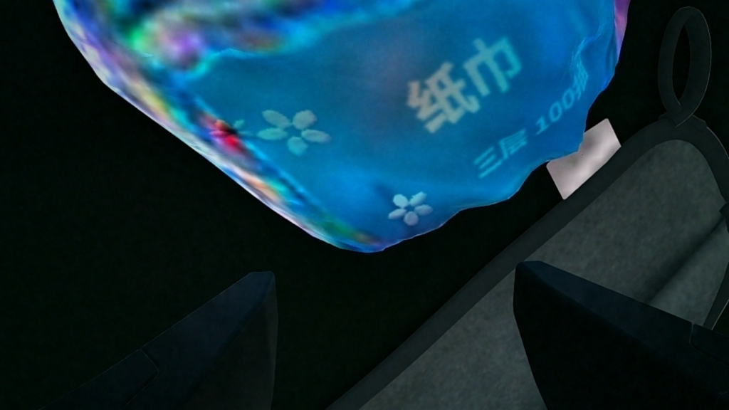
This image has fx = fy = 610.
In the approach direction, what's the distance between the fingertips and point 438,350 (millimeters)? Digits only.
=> 81
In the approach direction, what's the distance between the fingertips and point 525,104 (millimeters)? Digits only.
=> 47
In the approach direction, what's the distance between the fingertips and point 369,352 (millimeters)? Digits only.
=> 81
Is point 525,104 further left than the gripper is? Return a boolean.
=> false
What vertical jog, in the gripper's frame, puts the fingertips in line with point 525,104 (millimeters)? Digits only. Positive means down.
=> -25
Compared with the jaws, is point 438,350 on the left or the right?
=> right
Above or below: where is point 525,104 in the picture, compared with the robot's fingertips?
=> above
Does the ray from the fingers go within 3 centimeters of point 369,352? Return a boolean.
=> false
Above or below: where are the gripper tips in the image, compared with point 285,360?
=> above
